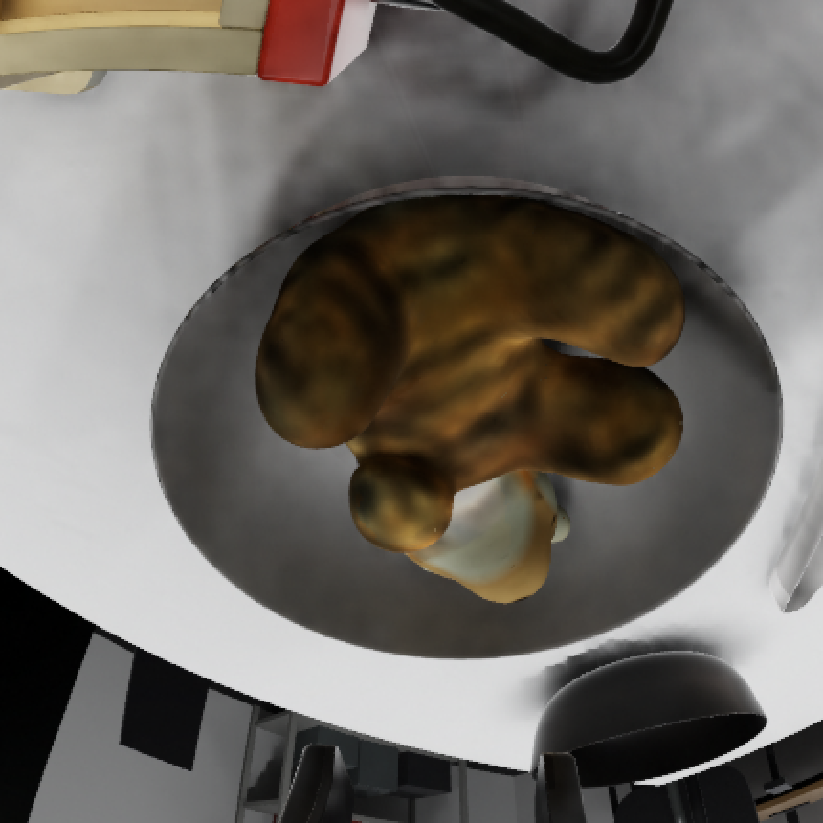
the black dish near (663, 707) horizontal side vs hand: right
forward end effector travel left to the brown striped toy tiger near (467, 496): 9 cm
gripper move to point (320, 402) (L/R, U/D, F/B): 2 cm to the left, then 7 cm up, then 2 cm forward
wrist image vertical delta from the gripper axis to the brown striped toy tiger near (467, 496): 2 cm up
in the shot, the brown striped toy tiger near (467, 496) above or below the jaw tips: above
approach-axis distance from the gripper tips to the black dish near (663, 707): 14 cm
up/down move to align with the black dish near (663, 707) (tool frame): 15 cm down
